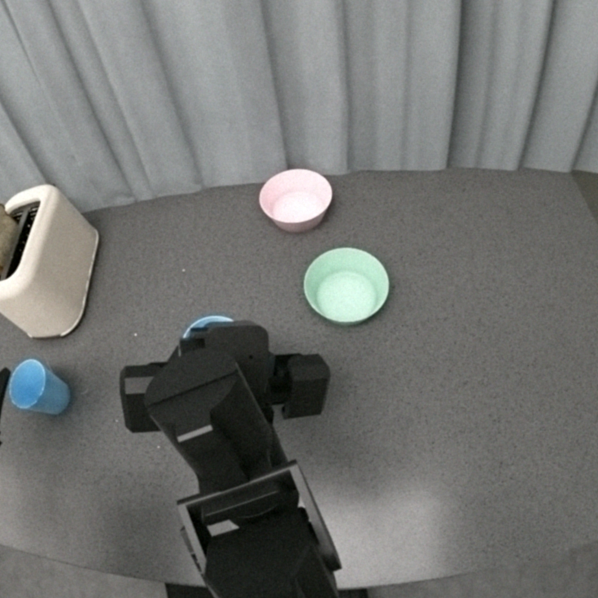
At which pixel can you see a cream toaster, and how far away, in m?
(48,233), 0.535 m

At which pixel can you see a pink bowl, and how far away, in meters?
[290,197], 0.682 meters

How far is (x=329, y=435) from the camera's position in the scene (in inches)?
19.44

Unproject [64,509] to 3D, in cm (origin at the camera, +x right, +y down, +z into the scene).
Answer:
(-34.7, 31.1, 46.7)

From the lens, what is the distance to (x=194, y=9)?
1.485 feet

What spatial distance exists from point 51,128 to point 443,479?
83.0 centimetres

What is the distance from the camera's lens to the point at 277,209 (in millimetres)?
672

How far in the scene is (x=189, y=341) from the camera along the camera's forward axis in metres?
0.28

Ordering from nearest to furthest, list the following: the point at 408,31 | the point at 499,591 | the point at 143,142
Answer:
1. the point at 408,31
2. the point at 143,142
3. the point at 499,591

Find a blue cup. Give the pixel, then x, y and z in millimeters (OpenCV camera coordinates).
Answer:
(31,376), at (-419, 118, 524)

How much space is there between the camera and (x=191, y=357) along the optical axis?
0.23m

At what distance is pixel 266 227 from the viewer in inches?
25.96

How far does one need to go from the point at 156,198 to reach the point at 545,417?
755 millimetres

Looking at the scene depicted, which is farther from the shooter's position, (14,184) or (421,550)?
(14,184)

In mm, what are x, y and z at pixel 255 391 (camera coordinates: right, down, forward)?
(-33, 71, 299)

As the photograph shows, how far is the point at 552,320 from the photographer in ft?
1.74

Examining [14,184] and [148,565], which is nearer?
[148,565]

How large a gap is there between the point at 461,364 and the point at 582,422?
20.8 cm

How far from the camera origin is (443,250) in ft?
1.98

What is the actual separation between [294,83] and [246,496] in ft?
1.89

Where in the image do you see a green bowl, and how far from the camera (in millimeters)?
(349, 294), 583 millimeters
